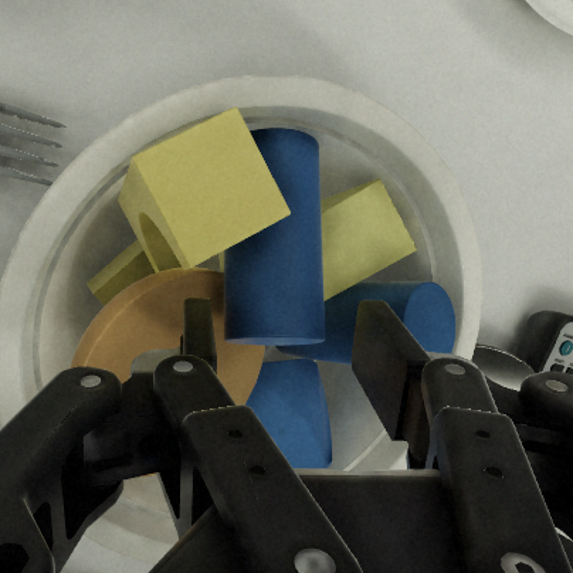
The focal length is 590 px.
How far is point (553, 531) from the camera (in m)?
0.077
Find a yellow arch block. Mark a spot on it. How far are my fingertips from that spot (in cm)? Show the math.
Where the fingertips would meet: at (280, 325), depth ≈ 17.1 cm
Yellow arch block: at (219, 203), depth ≈ 14.3 cm
Ahead = object depth - fingertip depth = 14.3 - 17.1 = -2.8 cm
Right of the fingertips ≈ -1.8 cm
Down from the fingertips ≈ -3.2 cm
Total distance = √(ahead² + right² + down²) = √((-2.8)² + (-1.8)² + (-3.2)²) = 4.6 cm
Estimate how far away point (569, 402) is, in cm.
11.3
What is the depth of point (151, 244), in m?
0.186
